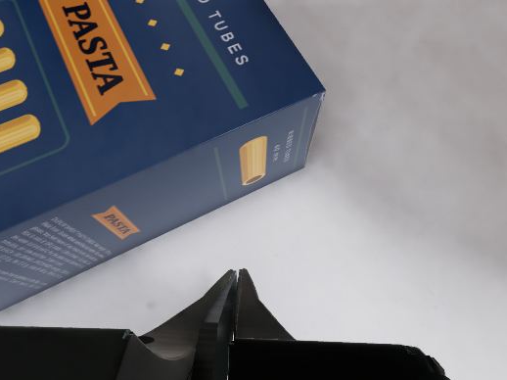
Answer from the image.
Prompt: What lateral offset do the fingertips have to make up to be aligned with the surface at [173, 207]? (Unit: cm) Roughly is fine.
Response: 4 to the left

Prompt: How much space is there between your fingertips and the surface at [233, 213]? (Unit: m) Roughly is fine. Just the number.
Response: 0.07

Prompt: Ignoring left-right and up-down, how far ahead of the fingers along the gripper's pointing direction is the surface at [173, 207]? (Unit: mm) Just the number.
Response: 43

